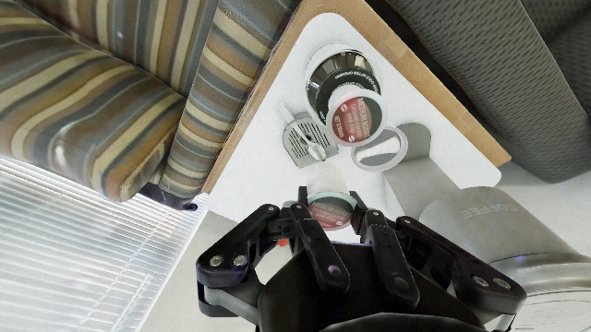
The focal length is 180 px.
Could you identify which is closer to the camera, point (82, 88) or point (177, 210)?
point (82, 88)

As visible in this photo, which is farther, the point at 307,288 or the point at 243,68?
the point at 243,68

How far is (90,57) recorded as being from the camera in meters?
0.483

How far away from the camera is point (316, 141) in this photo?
0.385 m

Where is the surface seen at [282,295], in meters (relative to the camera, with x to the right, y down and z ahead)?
(-0.005, 0.046, 0.064)

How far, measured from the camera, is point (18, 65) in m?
0.404

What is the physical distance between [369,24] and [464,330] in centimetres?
41.1

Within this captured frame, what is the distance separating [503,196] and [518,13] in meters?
0.346

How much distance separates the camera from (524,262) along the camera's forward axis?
0.501 feet

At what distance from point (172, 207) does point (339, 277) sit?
1081 mm

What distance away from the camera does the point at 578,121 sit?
405 millimetres

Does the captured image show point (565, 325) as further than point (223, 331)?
No

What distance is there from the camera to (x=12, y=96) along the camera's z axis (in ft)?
1.267

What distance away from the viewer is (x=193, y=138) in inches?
19.05

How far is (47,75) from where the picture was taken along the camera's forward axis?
42.4 centimetres

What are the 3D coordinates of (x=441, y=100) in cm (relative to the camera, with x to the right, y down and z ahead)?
(31.6, -14.0, 38.9)

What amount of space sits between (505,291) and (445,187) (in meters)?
0.338

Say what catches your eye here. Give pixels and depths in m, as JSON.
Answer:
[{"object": "silver spoon", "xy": [321, 156], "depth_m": 0.404}, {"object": "white coffee pod", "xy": [320, 176], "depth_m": 0.159}]
